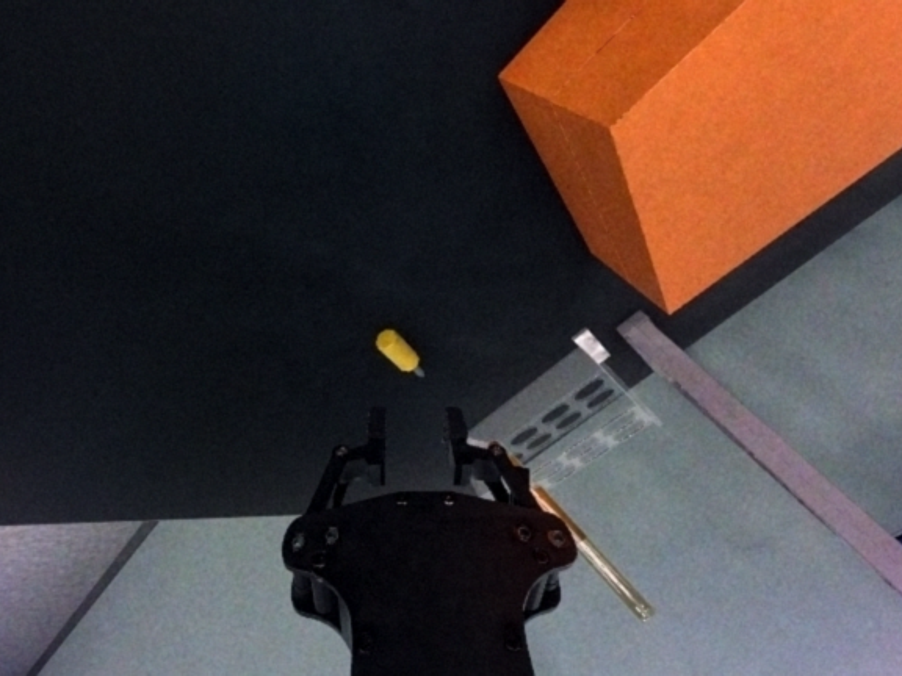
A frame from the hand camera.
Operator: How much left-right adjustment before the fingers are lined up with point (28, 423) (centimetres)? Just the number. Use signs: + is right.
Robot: -19.7
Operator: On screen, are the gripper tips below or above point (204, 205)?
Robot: Below
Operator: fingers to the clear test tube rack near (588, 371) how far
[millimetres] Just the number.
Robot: 246
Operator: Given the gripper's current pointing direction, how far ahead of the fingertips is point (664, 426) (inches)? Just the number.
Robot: 8.0
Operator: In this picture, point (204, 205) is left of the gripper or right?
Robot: left
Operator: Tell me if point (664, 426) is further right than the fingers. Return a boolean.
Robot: True
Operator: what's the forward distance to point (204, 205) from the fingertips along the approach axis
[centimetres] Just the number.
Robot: 2.0
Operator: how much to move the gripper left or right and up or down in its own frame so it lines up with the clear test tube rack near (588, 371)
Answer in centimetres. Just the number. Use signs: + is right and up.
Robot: [17.4, -7.3]
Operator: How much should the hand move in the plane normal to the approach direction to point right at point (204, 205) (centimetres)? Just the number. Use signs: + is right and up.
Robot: [-8.5, 9.8]
